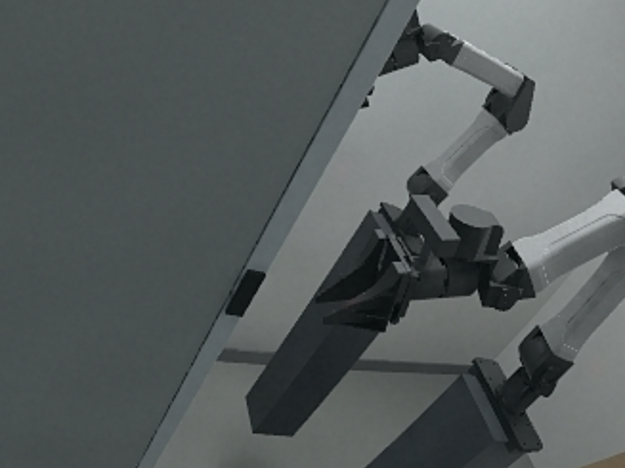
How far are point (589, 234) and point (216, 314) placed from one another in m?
0.499

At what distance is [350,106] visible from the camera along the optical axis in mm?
341

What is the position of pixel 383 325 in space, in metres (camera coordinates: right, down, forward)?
(0.090, 0.114, 0.640)

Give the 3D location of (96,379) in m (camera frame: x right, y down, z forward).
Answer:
(-0.198, 0.133, 0.432)

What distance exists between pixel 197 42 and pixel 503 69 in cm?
86.7

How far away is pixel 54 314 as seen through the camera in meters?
0.372

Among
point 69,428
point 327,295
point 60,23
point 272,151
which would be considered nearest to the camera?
point 60,23

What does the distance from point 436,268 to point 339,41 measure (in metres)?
0.392

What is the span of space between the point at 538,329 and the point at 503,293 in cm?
19.3

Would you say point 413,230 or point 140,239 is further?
point 413,230

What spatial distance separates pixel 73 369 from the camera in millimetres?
416

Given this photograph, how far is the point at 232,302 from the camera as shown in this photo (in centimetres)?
41.5

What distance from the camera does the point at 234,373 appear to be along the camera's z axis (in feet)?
6.852

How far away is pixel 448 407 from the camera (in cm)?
85.7

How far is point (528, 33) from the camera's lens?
159.9 cm

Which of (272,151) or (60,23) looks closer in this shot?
(60,23)

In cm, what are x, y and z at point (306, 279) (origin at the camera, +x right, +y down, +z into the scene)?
(-2.2, 17.6, 198.0)

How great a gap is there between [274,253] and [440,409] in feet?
2.017

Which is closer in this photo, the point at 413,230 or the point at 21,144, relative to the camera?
the point at 21,144

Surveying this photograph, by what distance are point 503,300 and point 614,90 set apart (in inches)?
70.21

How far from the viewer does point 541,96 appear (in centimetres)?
179.8

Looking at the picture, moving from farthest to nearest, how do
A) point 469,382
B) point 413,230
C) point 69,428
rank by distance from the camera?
point 413,230 > point 469,382 > point 69,428

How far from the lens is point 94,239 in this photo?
1.128 feet
